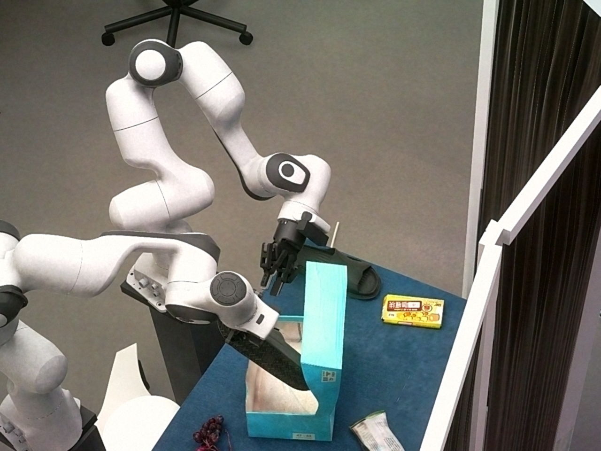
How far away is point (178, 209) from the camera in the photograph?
8.633 feet

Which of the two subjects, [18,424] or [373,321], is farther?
[373,321]

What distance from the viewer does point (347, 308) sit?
286.1 cm

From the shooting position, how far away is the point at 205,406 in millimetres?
2699

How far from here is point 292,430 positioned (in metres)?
2.60

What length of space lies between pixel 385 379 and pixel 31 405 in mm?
836

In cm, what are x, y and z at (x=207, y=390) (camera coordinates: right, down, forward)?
(-22.6, 40.1, 272.9)

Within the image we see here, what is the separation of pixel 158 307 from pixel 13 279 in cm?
81.3

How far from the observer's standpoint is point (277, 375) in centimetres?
254.2

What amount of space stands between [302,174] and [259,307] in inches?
17.53

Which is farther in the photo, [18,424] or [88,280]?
[18,424]

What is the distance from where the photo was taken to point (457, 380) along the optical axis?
1.46 meters

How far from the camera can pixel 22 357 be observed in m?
2.34

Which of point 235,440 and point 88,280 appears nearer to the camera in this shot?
point 88,280

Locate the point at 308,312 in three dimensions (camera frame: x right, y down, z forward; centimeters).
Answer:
(1.7, 19.2, 246.7)

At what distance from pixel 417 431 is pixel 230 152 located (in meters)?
0.80

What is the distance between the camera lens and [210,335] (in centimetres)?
300.6
